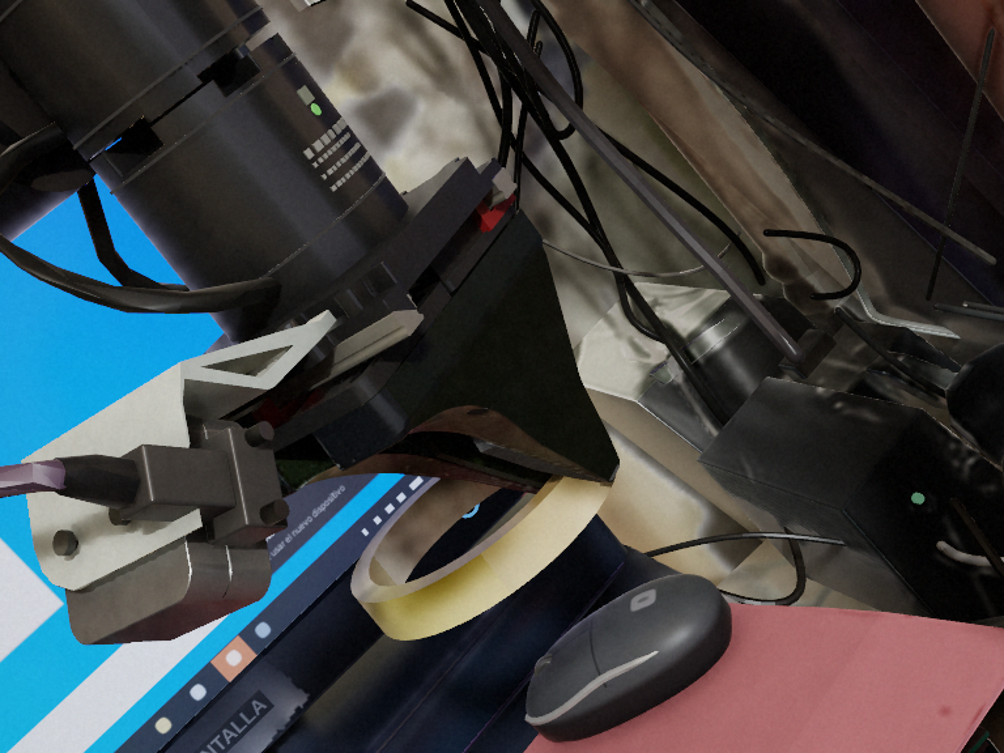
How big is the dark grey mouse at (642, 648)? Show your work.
Actual size ≈ 9.6 cm
Opposite edges: (526, 721), (724, 597)
Apparent size = √((724 - 526)² + (721 - 597)²) = 234 px
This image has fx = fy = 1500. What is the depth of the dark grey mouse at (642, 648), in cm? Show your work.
Depth = focal length · actual size / apparent size = 1500 · 9.6 / 234 = 61.5 cm
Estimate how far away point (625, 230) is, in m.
1.032
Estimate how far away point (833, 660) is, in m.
0.536
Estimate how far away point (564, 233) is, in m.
1.018
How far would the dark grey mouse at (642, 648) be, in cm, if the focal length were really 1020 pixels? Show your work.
Depth = focal length · actual size / apparent size = 1020 · 9.6 / 234 = 41.8 cm
